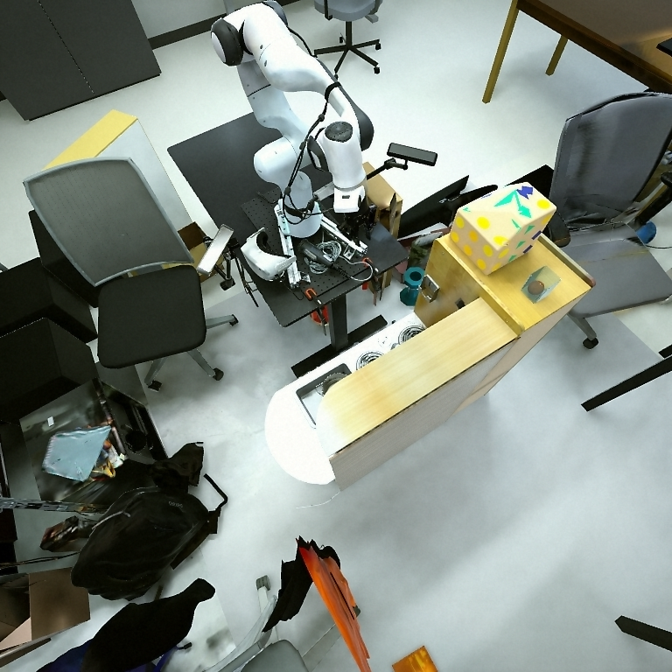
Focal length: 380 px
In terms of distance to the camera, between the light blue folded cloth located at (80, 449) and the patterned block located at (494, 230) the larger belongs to the light blue folded cloth.
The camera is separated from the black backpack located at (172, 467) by 1.64 m.
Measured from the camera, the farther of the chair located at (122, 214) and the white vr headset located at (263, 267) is the chair.
